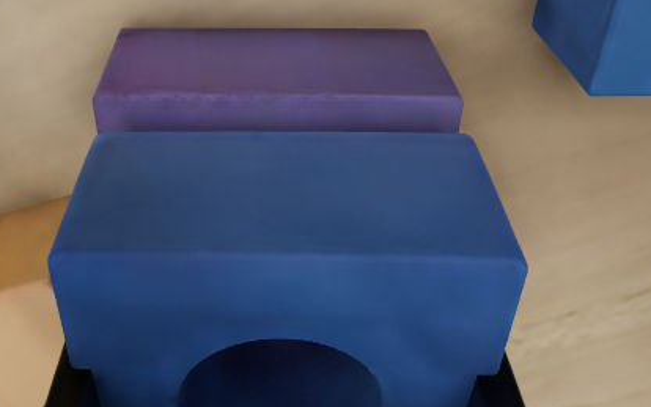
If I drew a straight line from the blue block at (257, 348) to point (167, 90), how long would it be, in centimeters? ~6.4 cm
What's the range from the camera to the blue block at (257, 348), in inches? ~6.5 in
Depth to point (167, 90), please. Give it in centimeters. ~14.2 cm
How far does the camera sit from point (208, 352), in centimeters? ~11.9 cm
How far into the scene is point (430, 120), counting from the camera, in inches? ~5.8 in
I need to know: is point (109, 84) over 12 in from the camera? No
